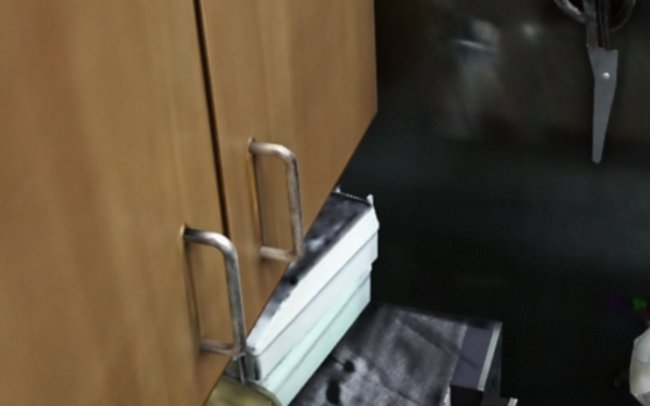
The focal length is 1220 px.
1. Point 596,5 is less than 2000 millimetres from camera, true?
yep
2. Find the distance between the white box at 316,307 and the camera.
The white box at 316,307 lies at roughly 1110 millimetres from the camera.
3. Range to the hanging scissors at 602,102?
Looking through the camera, the hanging scissors at 602,102 is about 1097 millimetres away.
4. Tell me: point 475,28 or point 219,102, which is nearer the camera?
In the depth comparison of point 475,28 and point 219,102, the closer one is point 219,102.
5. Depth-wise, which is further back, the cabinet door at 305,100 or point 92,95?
Of the cabinet door at 305,100 and point 92,95, the one with the larger depth is the cabinet door at 305,100.
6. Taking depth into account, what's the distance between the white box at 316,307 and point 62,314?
Measured in 3D, the distance from the white box at 316,307 to point 62,314 is 469 millimetres.
